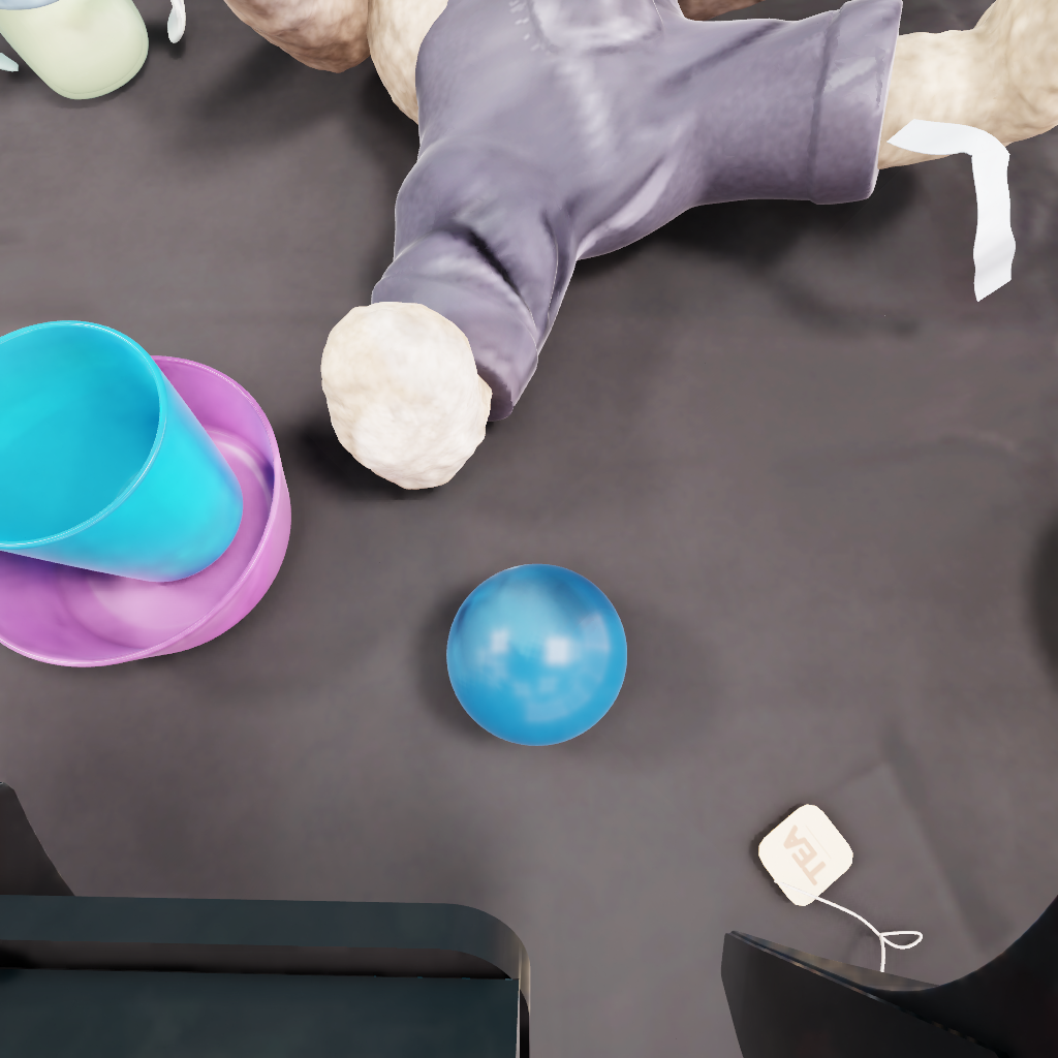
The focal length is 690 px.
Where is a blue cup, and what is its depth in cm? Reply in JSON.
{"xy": [118, 472], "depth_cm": 28.3}
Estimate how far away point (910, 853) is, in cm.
24.7
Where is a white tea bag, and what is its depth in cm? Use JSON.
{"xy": [807, 847], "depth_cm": 24.5}
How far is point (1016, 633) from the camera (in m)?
0.27
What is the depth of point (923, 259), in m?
0.32
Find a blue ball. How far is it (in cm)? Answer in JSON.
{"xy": [546, 636], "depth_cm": 21.4}
